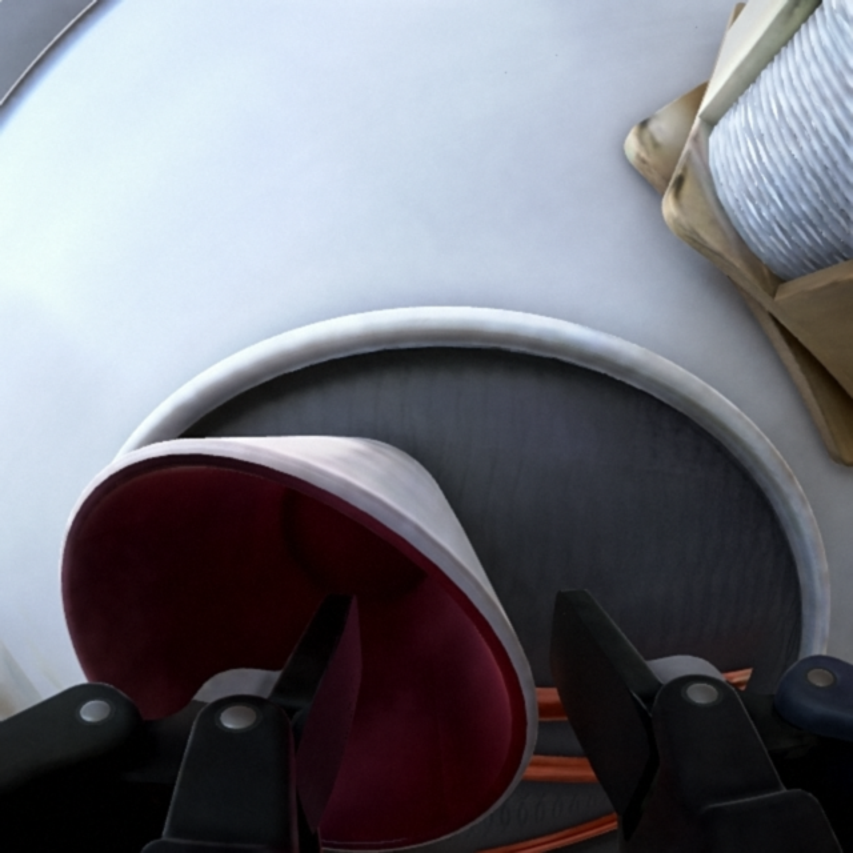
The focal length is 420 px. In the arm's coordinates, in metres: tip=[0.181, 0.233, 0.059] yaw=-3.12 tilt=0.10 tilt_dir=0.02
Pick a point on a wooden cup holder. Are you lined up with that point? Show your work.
Wooden cup holder: at (805, 304)
Where the gripper would land: (458, 584)
Offset right in the picture ~ 0.138 m
Offset up in the picture ~ 0.089 m
Picture right, in the arm's axes = (cos(yaw), sin(yaw)) = (cos(-3.12), sin(-3.12)) = (-1.000, -0.022)
Picture up, in the arm's axes = (-sin(yaw), cos(yaw)) = (0.022, -1.000)
Move = offset right * picture right + offset up * picture up = 0.138 * (-1.000, -0.022) + 0.089 * (0.022, -1.000) = (-0.136, -0.092) m
New position = tip + move = (0.181, 0.233) + (-0.136, -0.092) = (0.045, 0.141) m
Length of the move = sqrt((-0.136)**2 + (-0.092)**2) = 0.164 m
Lined up (within 0.02 m)? 0.164 >= 0.02, so no
